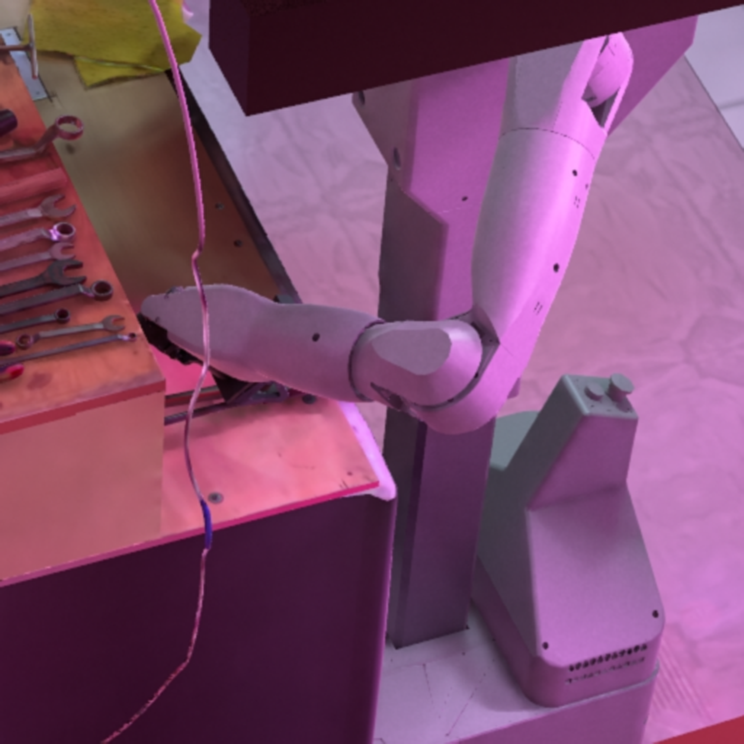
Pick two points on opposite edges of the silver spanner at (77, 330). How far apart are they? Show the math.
Actual span ≈ 11.4 cm
Edge pixels: (16, 342), (112, 324)
Span in pixels = sqrt((112 - 16)^2 + (342 - 324)^2) = 98 px
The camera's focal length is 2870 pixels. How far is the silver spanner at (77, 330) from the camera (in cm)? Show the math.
Distance = focal length * actual span / span in pixels = 2870 * 11.4 / 98 = 333.9 cm
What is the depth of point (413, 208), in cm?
374.3
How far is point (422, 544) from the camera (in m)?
4.19
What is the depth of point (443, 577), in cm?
427.3
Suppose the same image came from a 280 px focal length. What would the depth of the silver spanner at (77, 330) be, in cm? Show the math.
Distance = focal length * actual span / span in pixels = 280 * 11.4 / 98 = 32.6 cm
